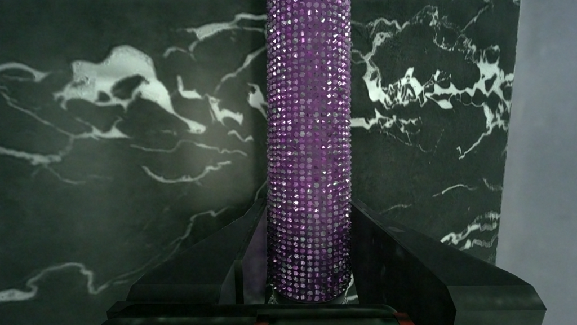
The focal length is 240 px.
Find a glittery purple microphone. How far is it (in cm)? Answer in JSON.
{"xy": [308, 149], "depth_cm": 9.3}
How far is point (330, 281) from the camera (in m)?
0.10
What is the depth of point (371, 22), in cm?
14.9
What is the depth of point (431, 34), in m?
0.17
